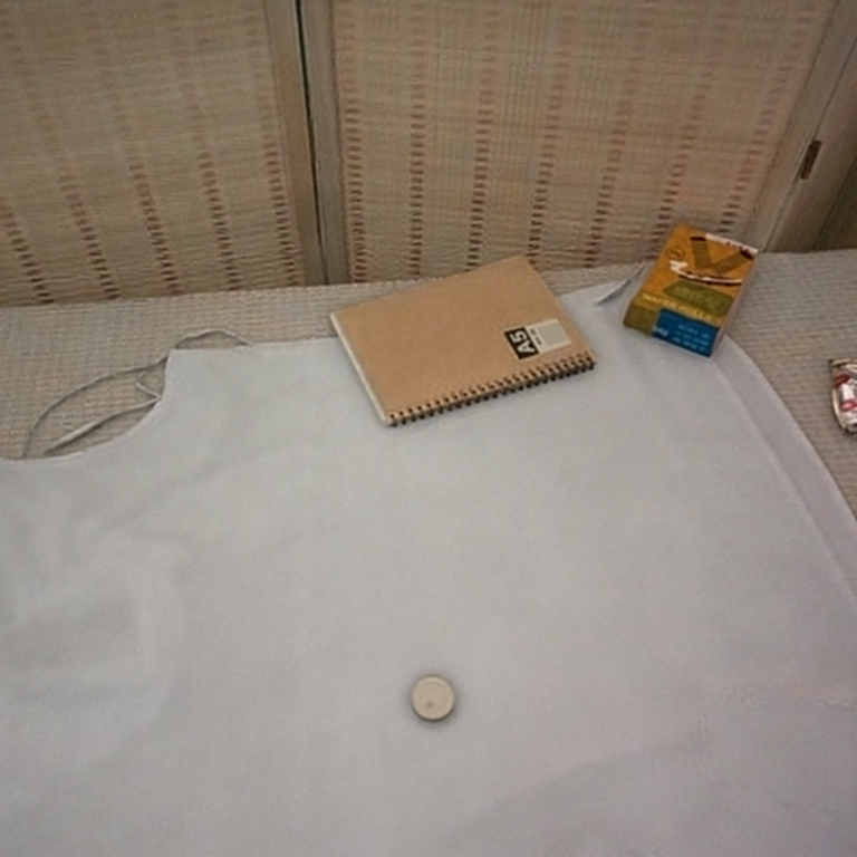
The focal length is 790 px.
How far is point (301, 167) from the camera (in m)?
0.826
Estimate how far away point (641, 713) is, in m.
0.542
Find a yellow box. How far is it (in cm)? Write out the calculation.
Pixel: (694, 307)
Edges: (651, 271), (737, 306)
Apparent size = sqrt((737 - 651)^2 + (306 - 271)^2) = 93 px
True size: about 8.8 cm
Depth = focal length * true size / apparent size = 790 * 8.8 / 93 = 74.8 cm
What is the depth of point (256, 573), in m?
0.601
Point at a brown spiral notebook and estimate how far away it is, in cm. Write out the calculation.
Pixel: (461, 339)
Edges: (356, 371), (564, 310)
Apparent size = sqrt((564 - 356)^2 + (371 - 310)^2) = 217 px
True size: about 21.2 cm
Depth = focal length * true size / apparent size = 790 * 21.2 / 217 = 77.2 cm
